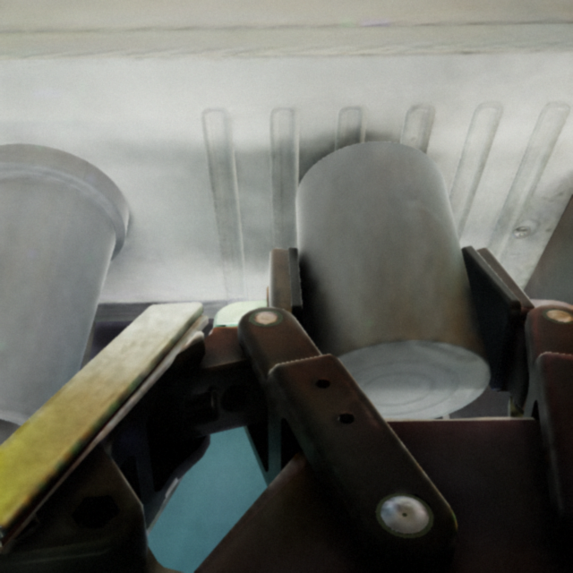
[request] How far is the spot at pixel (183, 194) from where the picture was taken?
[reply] About 0.190 metres.
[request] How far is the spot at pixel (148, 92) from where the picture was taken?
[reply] About 0.160 metres.
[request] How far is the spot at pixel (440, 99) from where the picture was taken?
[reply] About 0.165 metres.
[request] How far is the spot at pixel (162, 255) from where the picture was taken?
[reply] About 0.214 metres.
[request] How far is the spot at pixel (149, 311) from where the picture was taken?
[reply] About 0.120 metres.
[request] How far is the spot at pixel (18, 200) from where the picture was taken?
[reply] About 0.164 metres.
